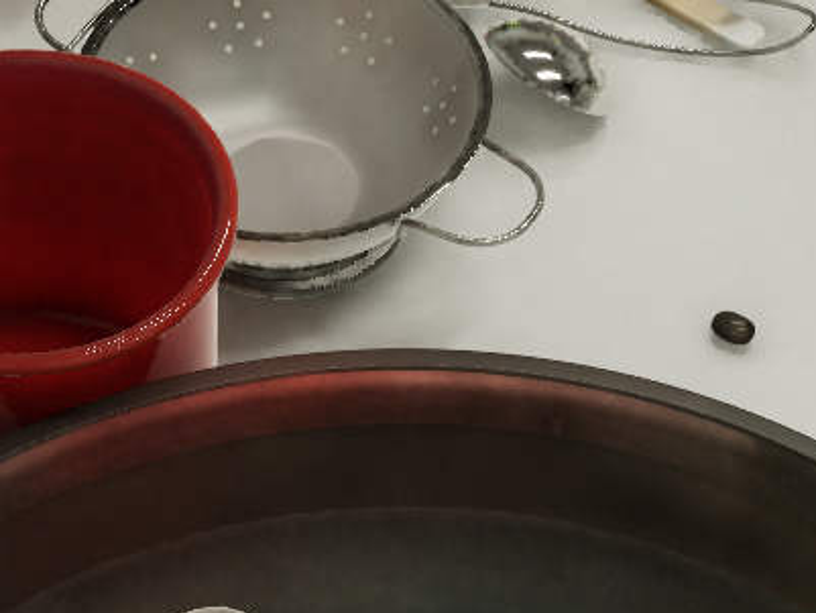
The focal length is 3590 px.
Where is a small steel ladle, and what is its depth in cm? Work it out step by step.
Pixel: (544, 43)
Endpoints: (496, 22), (612, 99)
Size in the image = sqrt((612 - 496)^2 + (99 - 22)^2) = 139 px
Actual size ≈ 3.4 cm
Distance from the camera = focal length * actual size / size in the image = 3590 * 3.4 / 139 = 87.8 cm
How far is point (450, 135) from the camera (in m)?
0.850
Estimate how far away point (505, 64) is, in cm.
86.8
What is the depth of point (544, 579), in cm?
77.7
